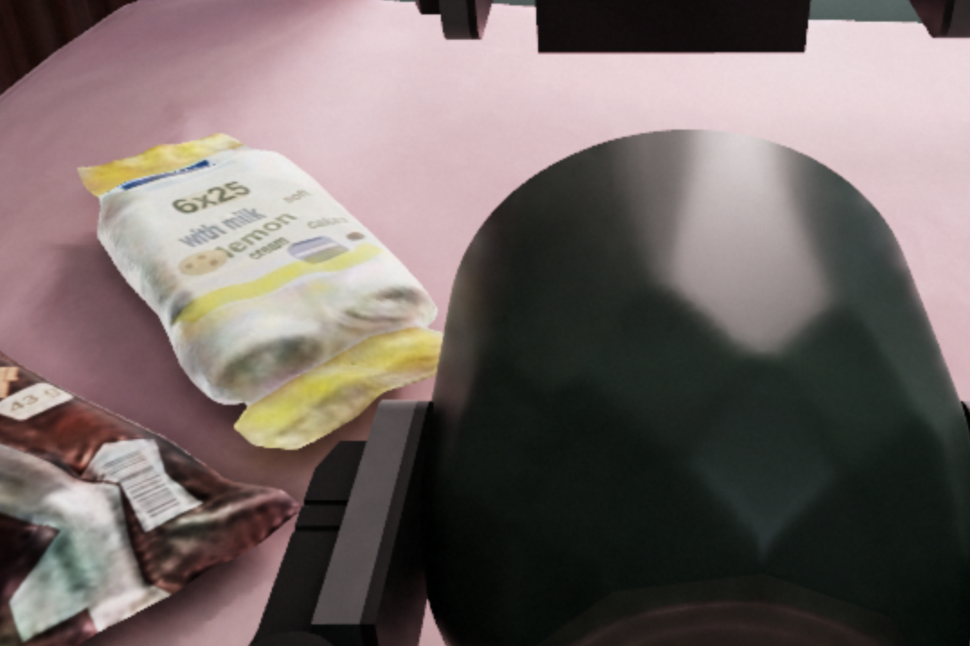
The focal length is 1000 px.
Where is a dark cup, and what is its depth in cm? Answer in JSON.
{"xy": [670, 371], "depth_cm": 10.7}
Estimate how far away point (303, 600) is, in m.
0.11
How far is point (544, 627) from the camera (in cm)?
10.1
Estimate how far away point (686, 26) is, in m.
0.33
